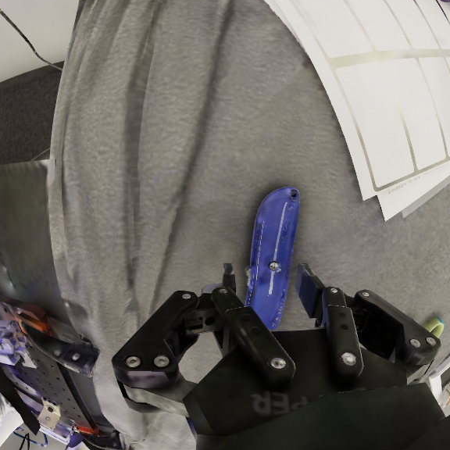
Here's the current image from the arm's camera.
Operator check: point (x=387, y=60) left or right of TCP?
Right, no doubt.
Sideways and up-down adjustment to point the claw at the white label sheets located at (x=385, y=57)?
Needs 10.2 centimetres to the right and 18.1 centimetres up to point at the white label sheets located at (x=385, y=57).
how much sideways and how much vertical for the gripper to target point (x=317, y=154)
4.1 centimetres to the right and 8.7 centimetres up in the gripper's frame.
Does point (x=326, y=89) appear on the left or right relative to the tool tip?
Pretty sure it's right.
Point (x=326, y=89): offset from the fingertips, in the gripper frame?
Measured from the fingertips in the tool frame, point (x=326, y=89) lies 4.3 centimetres to the right, 13.6 centimetres up and 1.1 centimetres forward.
